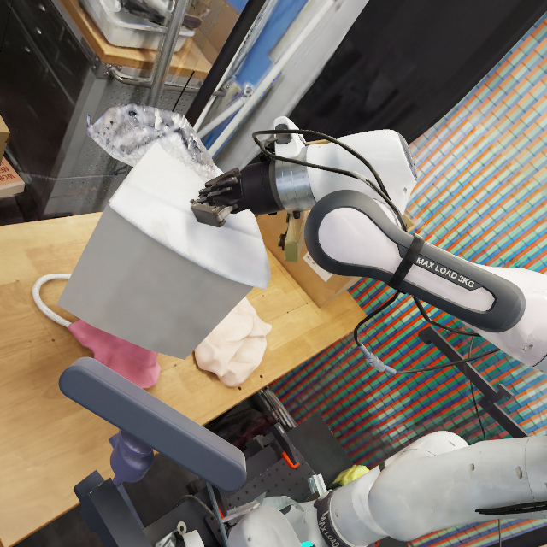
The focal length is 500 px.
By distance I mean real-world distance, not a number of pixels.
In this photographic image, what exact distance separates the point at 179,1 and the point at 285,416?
1.61 m

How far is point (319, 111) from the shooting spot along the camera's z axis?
182.2 cm

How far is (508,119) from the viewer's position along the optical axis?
152.2 centimetres

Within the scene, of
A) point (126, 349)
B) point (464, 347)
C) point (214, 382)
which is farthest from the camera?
point (464, 347)

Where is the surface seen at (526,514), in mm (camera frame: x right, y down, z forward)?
(354, 338, 698)

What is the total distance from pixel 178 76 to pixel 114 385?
171.5 centimetres

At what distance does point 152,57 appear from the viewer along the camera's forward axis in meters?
1.79

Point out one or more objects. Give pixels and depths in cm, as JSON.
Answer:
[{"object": "white rope", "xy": [34, 289], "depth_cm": 102.2}, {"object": "white container", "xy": [167, 297], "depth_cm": 80.4}]

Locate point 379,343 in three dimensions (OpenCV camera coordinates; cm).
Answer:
(41.0, 26.8, 192.2)

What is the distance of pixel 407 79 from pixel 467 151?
1.004 feet

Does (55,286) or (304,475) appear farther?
(304,475)

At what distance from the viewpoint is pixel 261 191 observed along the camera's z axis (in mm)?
691

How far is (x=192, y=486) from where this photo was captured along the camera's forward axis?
105.1cm

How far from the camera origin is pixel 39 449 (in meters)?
0.85

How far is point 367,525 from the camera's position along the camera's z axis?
877mm

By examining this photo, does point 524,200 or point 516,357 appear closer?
point 516,357

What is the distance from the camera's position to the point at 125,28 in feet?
5.42

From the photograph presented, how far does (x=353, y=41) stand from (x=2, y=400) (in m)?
1.51
